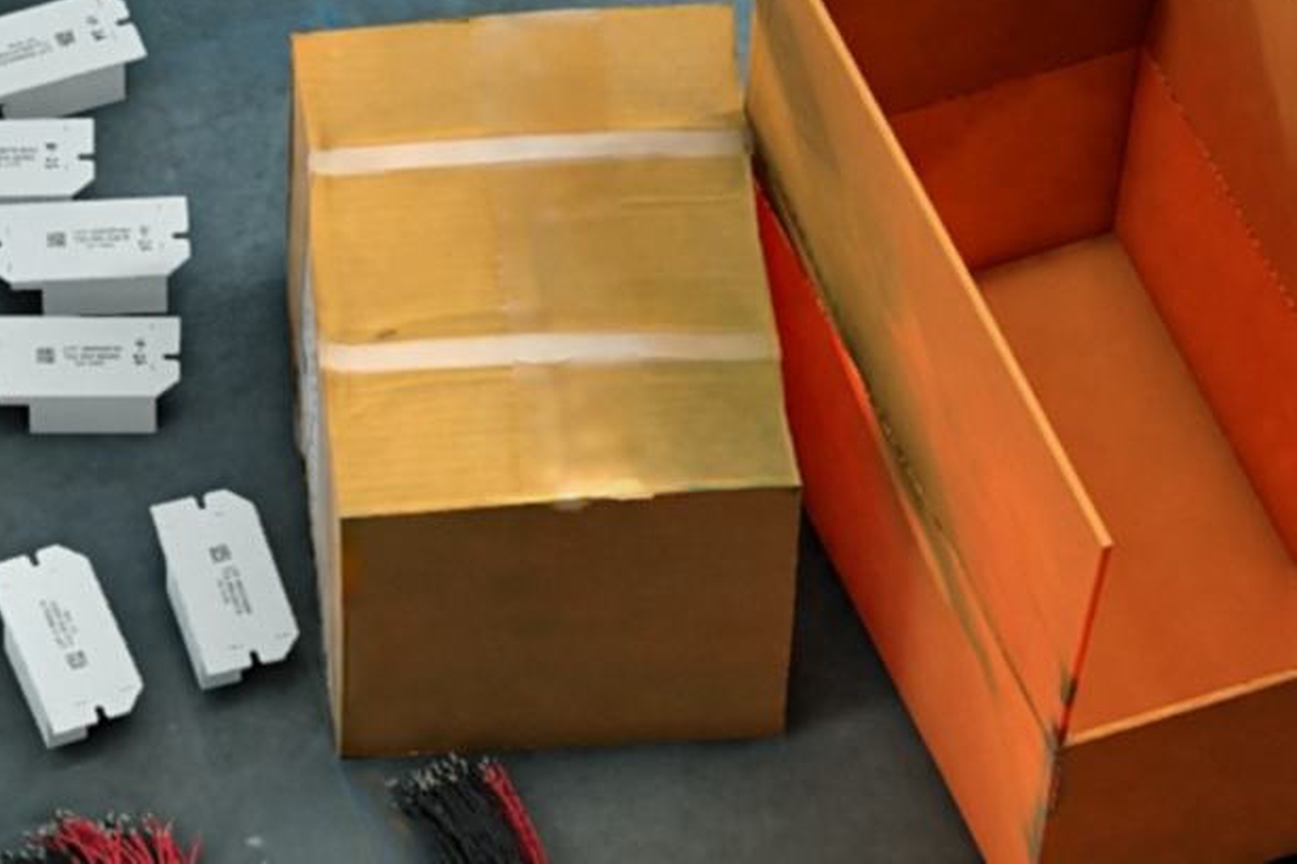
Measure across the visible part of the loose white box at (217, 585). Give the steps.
Actual span ≈ 4.4 cm
Opposite edges: (171, 601), (274, 566)
Apparent span = √((274 - 171)² + (601 - 566)²) = 109 px
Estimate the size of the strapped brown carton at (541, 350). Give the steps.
Actual span ≈ 28.7 cm
Opposite edges: (513, 15), (575, 747)
Apparent span = √((575 - 513)² + (747 - 15)²) = 735 px
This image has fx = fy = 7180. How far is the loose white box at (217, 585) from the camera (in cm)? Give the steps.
Distance from the camera = focal length × actual span / apparent span = 7180 × 4.4 / 109 = 289.8 cm
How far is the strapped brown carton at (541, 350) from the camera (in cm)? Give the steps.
Distance from the camera = focal length × actual span / apparent span = 7180 × 28.7 / 735 = 280.4 cm
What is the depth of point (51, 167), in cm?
294.8
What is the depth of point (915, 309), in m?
2.654
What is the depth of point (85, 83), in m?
2.983
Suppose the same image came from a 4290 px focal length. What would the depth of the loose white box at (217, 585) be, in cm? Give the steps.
Distance from the camera = focal length × actual span / apparent span = 4290 × 4.4 / 109 = 173.2 cm
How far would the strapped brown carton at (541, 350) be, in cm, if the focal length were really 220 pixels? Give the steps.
Distance from the camera = focal length × actual span / apparent span = 220 × 28.7 / 735 = 8.6 cm
